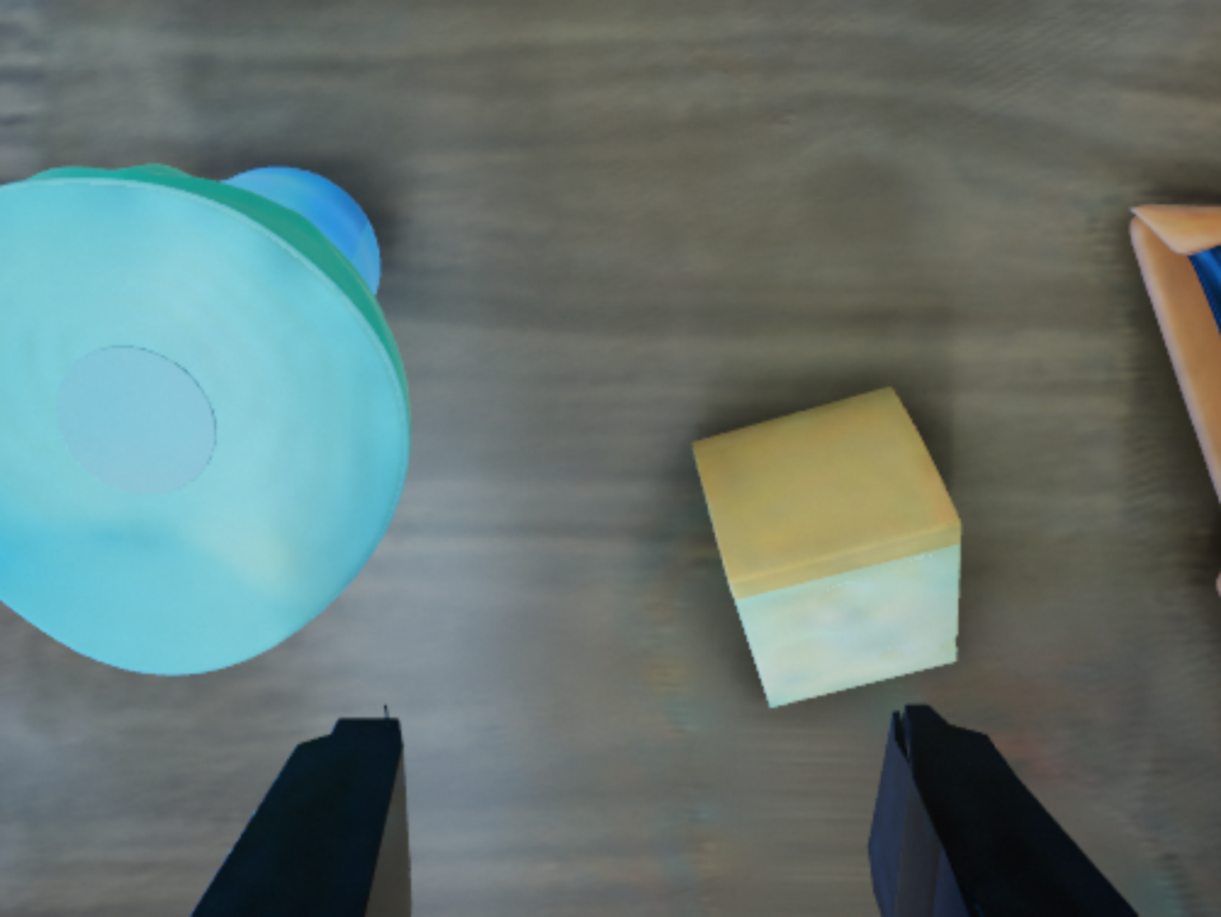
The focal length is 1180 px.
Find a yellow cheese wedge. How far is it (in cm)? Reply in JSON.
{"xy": [869, 609], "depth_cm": 20.0}
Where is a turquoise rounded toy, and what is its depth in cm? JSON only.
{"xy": [98, 475], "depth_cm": 13.3}
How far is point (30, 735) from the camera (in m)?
0.23
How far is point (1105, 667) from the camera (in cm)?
22.9
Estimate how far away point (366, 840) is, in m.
0.11
